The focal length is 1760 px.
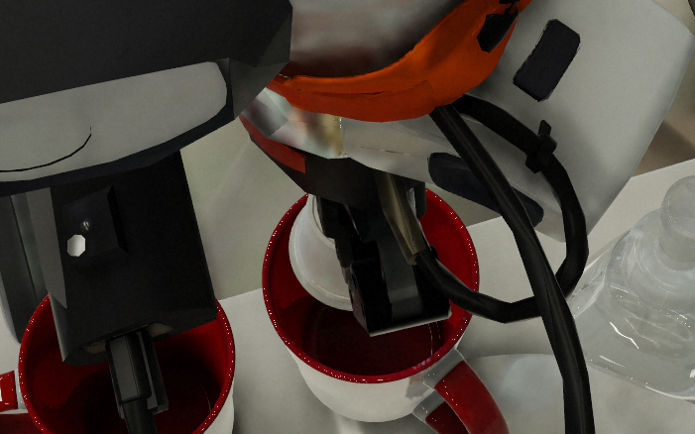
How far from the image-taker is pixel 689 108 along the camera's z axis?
1.03 metres

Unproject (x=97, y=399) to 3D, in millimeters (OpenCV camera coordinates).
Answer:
(-115, 84, 804)

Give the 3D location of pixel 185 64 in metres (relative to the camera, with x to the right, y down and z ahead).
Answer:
(-0.032, -0.031, 0.353)

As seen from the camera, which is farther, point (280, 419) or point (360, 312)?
point (280, 419)

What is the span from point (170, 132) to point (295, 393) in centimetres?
43.6

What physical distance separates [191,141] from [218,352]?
14.36 inches

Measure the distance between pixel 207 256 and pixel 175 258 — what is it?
552 millimetres

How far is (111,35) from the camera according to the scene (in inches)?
13.53

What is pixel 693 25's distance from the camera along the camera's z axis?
40.99 inches

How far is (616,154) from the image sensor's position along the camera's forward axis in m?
0.44

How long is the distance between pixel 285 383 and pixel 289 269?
0.274ft

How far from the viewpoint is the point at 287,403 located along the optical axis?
806 millimetres

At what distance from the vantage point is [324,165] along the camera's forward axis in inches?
19.75

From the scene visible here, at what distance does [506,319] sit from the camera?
17.91 inches

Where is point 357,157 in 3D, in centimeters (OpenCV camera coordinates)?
(0.3, -1.6, 45.8)

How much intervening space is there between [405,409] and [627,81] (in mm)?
360

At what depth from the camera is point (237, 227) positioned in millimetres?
1015

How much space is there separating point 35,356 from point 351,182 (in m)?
0.25

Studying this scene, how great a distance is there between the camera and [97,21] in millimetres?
342
